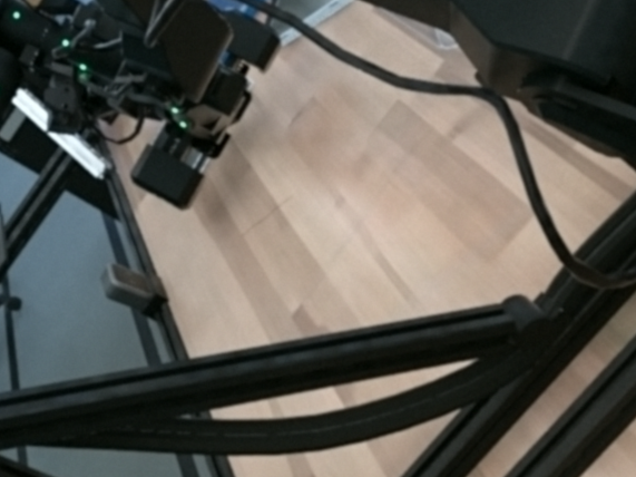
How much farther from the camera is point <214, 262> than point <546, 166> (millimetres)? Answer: 271 mm
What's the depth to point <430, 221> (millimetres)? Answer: 680 mm
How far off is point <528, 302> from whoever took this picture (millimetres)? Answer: 516 mm
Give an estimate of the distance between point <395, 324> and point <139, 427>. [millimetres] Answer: 137 mm
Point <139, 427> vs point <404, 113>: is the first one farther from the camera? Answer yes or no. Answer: No
